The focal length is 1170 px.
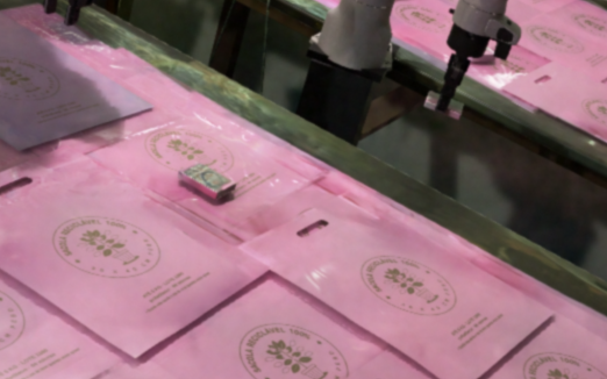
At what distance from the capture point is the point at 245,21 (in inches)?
158.45

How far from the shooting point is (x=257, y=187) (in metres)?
1.971

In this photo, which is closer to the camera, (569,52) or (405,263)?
(405,263)

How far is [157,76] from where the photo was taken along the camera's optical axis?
2227mm

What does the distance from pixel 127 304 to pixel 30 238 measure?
18.4 centimetres

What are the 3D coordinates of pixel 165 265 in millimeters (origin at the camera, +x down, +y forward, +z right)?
(110, 1686, -198)

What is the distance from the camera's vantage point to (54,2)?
2.016 m

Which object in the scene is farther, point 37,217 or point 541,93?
point 541,93

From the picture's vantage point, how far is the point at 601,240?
362.6 cm

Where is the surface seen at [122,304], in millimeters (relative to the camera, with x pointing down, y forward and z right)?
(155, 1586, -245)

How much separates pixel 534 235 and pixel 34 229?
2350 mm

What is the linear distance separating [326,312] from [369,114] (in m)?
1.664

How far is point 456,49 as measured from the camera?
2173mm

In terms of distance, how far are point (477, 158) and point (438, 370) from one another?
2.183 m

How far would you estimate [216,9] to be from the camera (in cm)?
411.6

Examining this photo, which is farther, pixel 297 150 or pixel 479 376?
pixel 297 150

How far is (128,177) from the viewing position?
6.196ft
